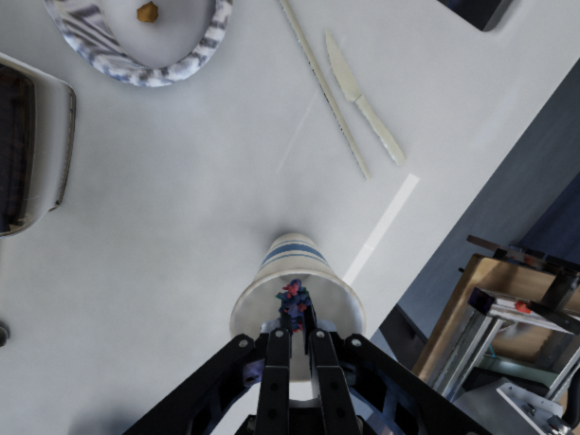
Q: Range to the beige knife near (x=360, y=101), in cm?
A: 19.5 centimeters
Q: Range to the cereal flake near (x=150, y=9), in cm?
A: 17.1 centimeters
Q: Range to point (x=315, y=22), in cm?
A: 18.2 centimeters
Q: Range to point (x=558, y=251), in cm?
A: 119.5 centimeters
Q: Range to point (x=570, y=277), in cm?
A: 32.7 centimeters
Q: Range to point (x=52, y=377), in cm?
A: 27.4 centimeters
